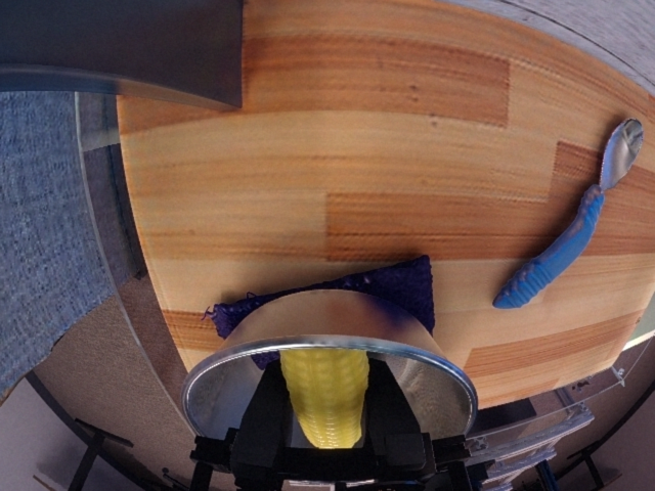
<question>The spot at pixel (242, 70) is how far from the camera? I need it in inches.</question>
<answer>Maybe 3.3 in.</answer>
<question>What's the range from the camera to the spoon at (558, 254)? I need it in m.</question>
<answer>Approximately 0.098 m.</answer>
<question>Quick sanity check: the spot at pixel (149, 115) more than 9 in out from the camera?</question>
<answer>No.</answer>
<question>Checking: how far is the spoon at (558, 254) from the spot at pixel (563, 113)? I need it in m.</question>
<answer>roughly 0.064 m</answer>
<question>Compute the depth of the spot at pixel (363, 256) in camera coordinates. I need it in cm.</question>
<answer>The spot at pixel (363, 256) sits about 11.6 cm away.</answer>
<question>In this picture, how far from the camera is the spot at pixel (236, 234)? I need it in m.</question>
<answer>Its depth is about 0.112 m.</answer>
